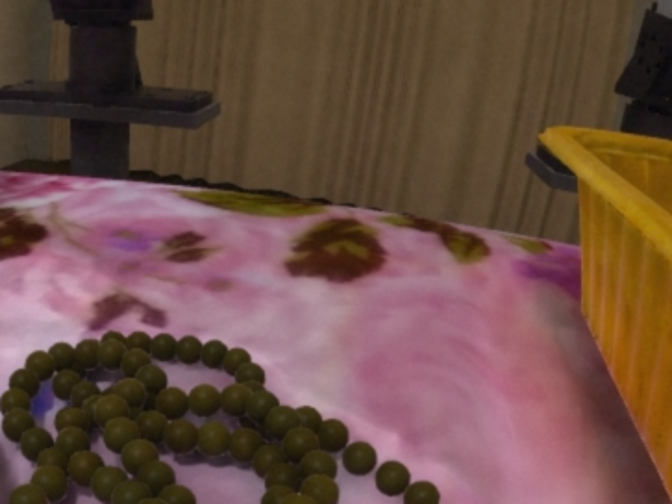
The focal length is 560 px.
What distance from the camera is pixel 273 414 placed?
125mm

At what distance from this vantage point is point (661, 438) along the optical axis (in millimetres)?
130

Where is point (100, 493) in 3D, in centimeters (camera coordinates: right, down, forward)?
(-4.7, 5.0, 9.9)

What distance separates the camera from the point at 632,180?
20.3 cm

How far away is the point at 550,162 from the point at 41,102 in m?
0.442

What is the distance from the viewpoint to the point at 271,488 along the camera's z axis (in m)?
0.110

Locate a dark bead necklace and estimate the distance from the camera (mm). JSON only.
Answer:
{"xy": [139, 395], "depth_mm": 124}

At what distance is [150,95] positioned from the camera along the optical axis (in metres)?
0.442

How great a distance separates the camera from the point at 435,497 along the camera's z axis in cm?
11.7

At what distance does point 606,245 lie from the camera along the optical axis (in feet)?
0.556

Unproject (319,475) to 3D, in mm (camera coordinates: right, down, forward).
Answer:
(-3, 47, 110)

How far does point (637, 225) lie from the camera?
0.389 ft
